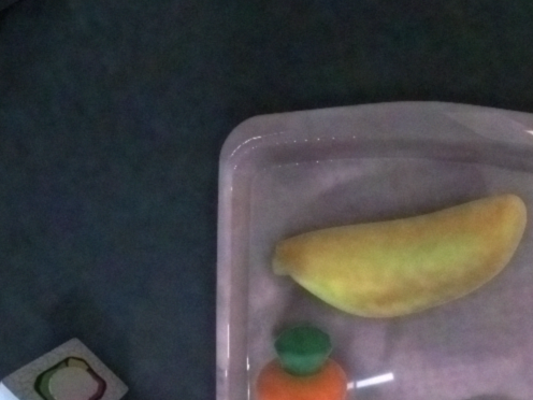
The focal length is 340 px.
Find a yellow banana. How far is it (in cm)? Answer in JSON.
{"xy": [318, 262], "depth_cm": 11.3}
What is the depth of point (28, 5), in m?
0.140
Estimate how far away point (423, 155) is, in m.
0.126
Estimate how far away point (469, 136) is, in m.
0.115
